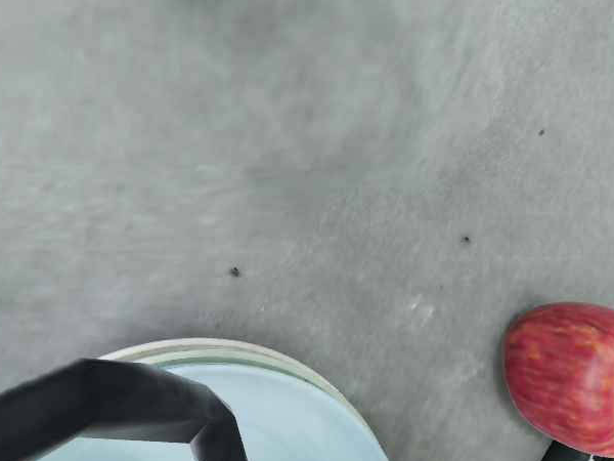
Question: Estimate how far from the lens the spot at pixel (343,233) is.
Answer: The range from the camera to the spot at pixel (343,233) is 28.4 centimetres.

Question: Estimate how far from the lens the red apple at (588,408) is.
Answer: The range from the camera to the red apple at (588,408) is 27.2 centimetres.

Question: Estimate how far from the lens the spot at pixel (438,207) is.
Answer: The range from the camera to the spot at pixel (438,207) is 30.2 centimetres.

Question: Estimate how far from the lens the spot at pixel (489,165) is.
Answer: The range from the camera to the spot at pixel (489,165) is 31.1 centimetres.

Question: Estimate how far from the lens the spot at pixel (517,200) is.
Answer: The range from the camera to the spot at pixel (517,200) is 32.1 centimetres.

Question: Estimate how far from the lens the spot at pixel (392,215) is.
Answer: The range from the camera to the spot at pixel (392,215) is 29.3 centimetres.

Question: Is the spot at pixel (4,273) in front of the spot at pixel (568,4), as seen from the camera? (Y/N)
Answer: Y.

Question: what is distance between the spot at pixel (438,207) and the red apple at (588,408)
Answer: The Euclidean distance from the spot at pixel (438,207) to the red apple at (588,408) measures 10.8 centimetres.

